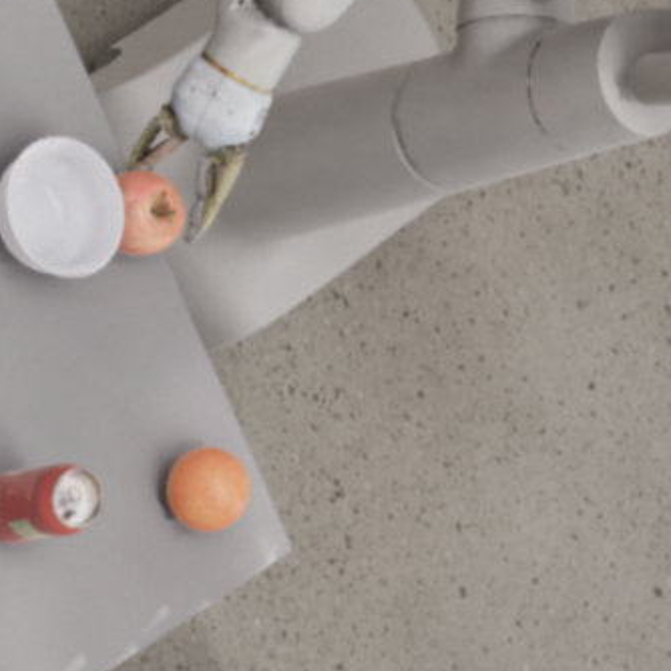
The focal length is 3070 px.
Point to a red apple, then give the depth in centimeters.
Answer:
[157, 228], 285.1 centimeters

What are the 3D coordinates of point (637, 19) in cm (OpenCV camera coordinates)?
(31.3, -32.8, 322.6)

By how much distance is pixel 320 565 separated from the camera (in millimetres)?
4166

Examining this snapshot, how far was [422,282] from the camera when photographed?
4358 mm

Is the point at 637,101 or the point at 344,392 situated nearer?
the point at 637,101

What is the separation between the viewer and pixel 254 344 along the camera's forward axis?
4145 millimetres

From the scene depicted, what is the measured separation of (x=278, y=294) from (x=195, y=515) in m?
0.964

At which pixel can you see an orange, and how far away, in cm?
[201,483], 285.1 cm

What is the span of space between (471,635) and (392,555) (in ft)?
0.587

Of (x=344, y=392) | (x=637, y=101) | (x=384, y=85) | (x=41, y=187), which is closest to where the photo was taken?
(x=41, y=187)

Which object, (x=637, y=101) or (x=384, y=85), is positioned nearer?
(x=637, y=101)

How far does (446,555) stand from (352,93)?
1005 millimetres

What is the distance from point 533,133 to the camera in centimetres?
329.3

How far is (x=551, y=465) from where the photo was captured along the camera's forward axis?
4.472 meters

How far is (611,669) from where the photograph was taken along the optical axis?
176.93 inches

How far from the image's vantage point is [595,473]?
4.528m

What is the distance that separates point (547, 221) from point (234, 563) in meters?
1.684

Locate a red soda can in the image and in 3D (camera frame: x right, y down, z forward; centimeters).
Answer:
(57, 491), at (-24.3, 13.6, 267.9)

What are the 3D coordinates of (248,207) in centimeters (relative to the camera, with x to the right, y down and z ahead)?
(-10.4, -15.1, 365.9)

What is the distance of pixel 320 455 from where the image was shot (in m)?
4.193

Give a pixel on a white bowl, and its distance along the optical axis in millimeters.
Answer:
(75, 221), 2852 millimeters
